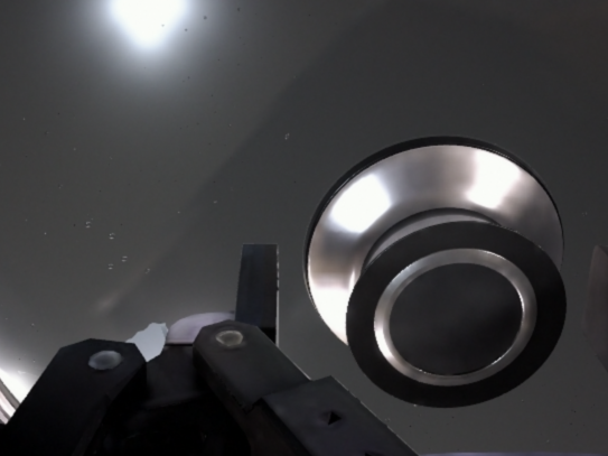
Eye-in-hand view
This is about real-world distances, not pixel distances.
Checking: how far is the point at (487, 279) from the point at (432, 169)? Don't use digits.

Twenty-eight millimetres.

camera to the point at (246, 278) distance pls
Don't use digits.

One hundred forty-seven millimetres.

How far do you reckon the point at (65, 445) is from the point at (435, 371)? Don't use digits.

Ninety-three millimetres.

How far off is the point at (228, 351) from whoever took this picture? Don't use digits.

One hundred seventeen millimetres.

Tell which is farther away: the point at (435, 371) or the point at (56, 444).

The point at (435, 371).

